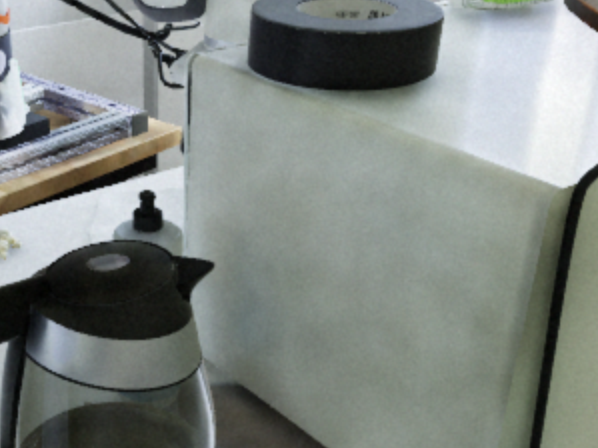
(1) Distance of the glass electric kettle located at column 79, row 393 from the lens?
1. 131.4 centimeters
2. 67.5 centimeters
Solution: 2
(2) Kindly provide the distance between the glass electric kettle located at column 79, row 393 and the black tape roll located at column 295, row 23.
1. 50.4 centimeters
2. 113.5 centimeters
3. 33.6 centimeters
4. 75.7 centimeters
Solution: 3
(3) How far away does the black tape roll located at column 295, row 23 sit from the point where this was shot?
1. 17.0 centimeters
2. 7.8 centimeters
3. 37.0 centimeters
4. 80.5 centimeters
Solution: 4
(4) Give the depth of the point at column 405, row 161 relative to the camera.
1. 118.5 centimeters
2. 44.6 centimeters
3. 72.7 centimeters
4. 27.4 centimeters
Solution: 3
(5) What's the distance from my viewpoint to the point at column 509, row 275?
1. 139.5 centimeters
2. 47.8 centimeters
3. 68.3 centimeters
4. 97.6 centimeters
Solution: 3
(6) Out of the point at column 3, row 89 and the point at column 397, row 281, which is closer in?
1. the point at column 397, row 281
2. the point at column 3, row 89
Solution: 1
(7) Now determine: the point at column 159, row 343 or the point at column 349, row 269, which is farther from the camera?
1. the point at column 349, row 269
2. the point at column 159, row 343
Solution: 1
